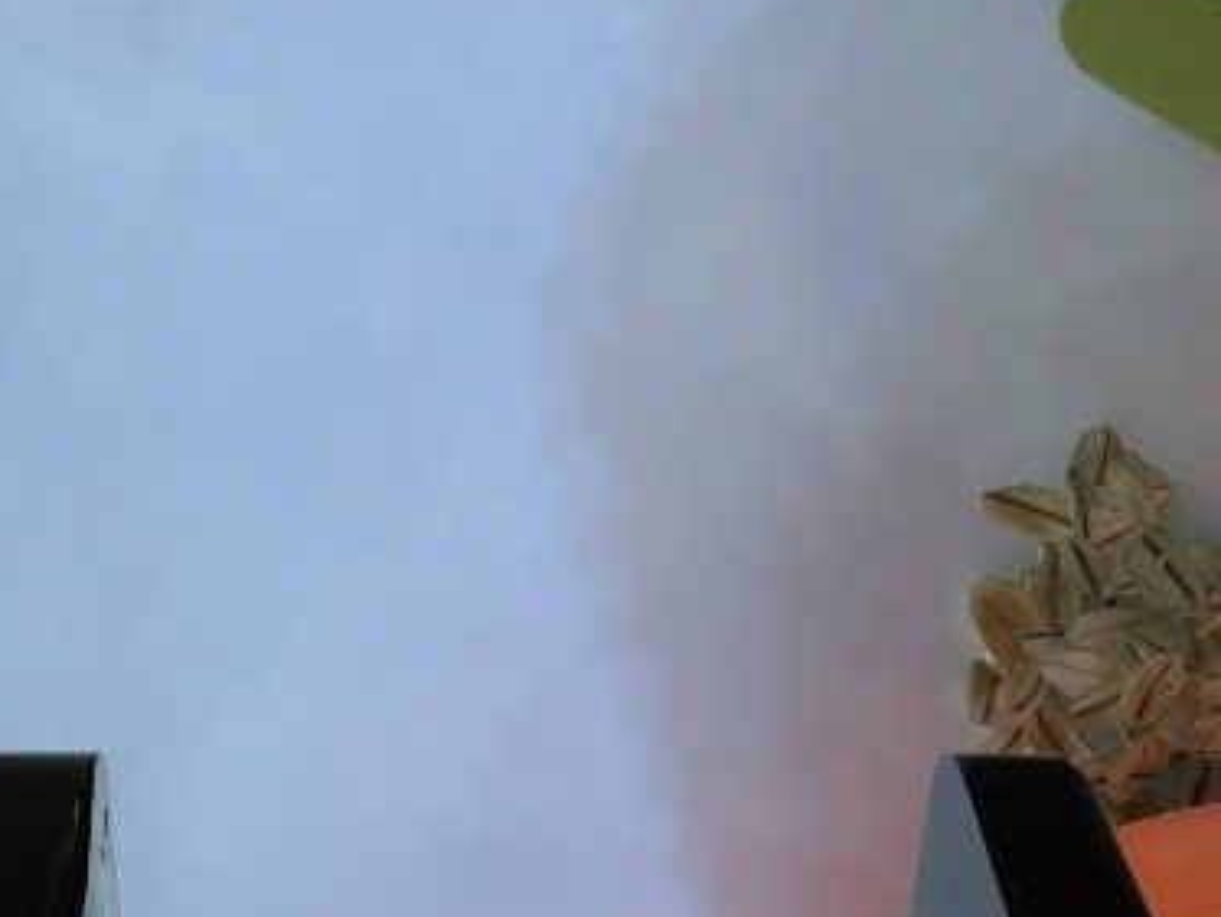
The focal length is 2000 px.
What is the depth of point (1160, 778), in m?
0.223
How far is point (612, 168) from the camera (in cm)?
21.9
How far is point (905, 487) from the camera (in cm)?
22.1
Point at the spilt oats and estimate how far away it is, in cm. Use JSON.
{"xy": [1114, 637], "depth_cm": 22.0}
